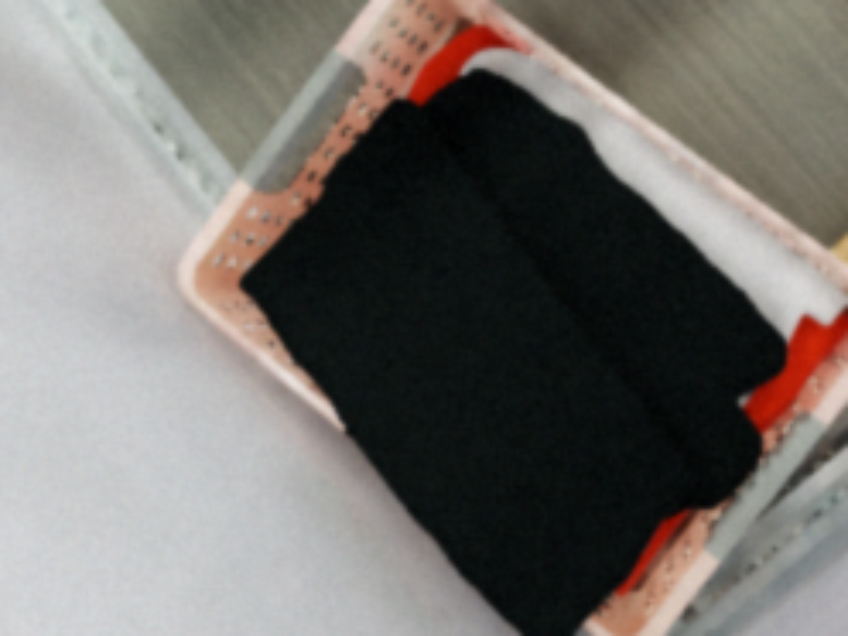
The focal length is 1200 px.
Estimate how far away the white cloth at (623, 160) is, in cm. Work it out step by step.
Actual size ≈ 21.6 cm
Opposite edges: (487, 51), (827, 324)
Size in pixels = √((827 − 487)² + (324 − 51)²) = 436 px
Depth = focal length × actual size / size in pixels = 1200 × 21.6 / 436 = 59.4 cm
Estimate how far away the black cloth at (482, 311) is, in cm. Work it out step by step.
Actual size ≈ 24.0 cm
Opposite edges: (335, 161), (679, 512)
Size in pixels = √((679 − 335)² + (512 − 161)²) = 491 px
Depth = focal length × actual size / size in pixels = 1200 × 24.0 / 491 = 58.7 cm
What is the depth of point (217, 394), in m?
0.554
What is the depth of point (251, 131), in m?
0.681
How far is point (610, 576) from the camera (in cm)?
55.6
